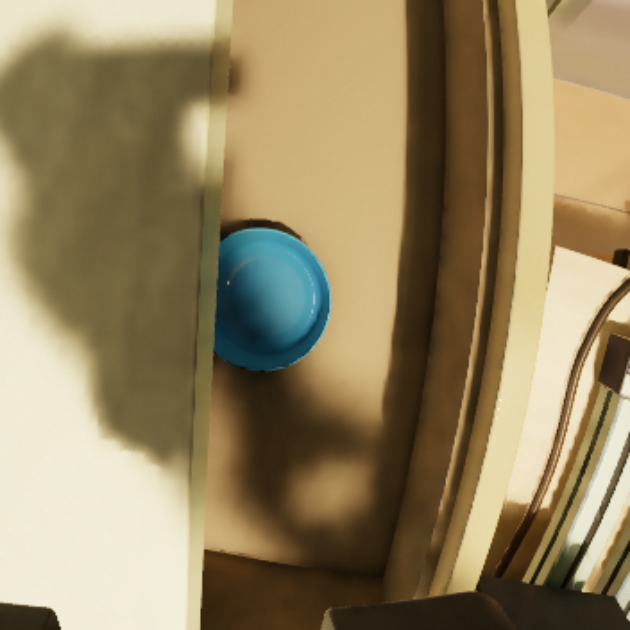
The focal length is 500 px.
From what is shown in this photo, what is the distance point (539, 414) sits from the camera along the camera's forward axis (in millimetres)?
363

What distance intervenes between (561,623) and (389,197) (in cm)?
36.2

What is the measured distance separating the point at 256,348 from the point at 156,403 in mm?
213

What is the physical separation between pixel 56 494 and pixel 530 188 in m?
0.302

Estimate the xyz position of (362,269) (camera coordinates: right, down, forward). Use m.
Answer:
(0.041, -0.040, 0.431)

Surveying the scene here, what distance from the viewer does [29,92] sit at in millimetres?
212

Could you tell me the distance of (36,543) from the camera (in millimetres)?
242

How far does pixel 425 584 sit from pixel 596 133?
1.154 m

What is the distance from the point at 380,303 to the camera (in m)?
0.433

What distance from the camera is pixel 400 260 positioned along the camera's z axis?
42.8 cm

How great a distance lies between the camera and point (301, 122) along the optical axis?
0.421 meters

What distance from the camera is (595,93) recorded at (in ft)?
3.394

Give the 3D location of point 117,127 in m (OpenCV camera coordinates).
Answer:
(-0.089, -0.091, 0.212)

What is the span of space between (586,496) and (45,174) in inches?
16.11

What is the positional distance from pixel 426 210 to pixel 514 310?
0.646ft

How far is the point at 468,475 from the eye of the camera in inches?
10.98

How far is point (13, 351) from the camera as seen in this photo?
22.9cm

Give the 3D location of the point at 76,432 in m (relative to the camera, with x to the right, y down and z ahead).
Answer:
(-0.122, 0.059, 0.231)
